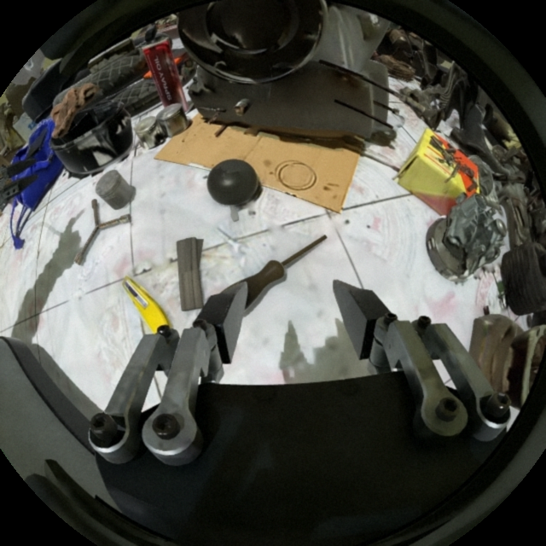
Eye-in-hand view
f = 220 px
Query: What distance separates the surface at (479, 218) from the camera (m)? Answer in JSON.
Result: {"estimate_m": 0.213}
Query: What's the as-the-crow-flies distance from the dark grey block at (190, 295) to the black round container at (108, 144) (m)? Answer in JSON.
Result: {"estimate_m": 0.366}
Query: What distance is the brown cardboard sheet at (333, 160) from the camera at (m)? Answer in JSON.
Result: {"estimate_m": 0.343}
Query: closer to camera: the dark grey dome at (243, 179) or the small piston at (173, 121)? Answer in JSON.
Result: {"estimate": "dark grey dome"}
